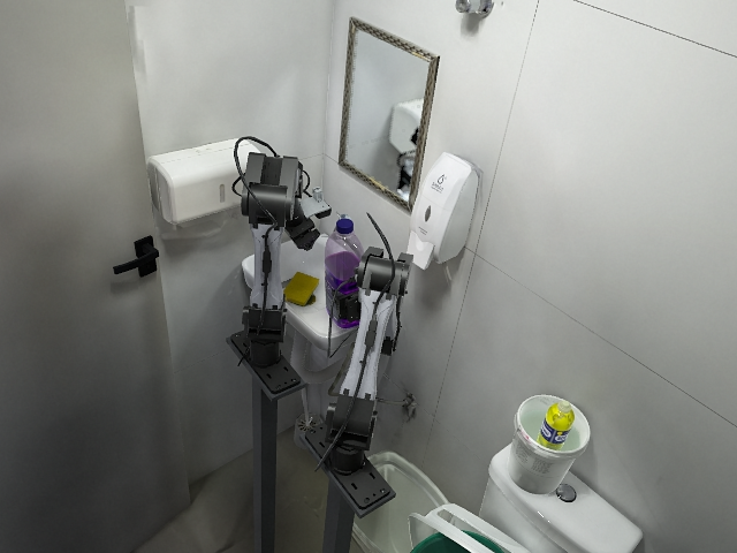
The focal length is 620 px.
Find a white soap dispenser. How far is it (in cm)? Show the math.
Pixel: (439, 226)
Opposite edges: (434, 244), (457, 156)
Apparent size = sqrt((457 - 434)^2 + (244 - 156)^2) = 91 px
True size: about 20.4 cm
Distance from the camera = focal length * true size / apparent size = 620 * 20.4 / 91 = 139.0 cm
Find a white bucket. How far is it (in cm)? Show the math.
Pixel: (536, 477)
Opposite edges: (514, 430), (574, 460)
Apparent size = sqrt((574 - 514)^2 + (460 - 430)^2) = 67 px
True size: about 13.9 cm
Distance from the camera = focal length * true size / apparent size = 620 * 13.9 / 67 = 128.6 cm
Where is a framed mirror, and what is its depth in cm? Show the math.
Pixel: (382, 141)
Opposite edges: (370, 186), (395, 34)
Apparent size = sqrt((395 - 370)^2 + (186 - 34)^2) = 154 px
True size: about 39.9 cm
Distance from the camera = focal length * true size / apparent size = 620 * 39.9 / 154 = 160.6 cm
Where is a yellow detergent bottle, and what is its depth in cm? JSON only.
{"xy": [560, 427], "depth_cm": 133.2}
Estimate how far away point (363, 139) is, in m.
1.635
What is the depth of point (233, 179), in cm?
146.0
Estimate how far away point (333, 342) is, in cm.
158.4
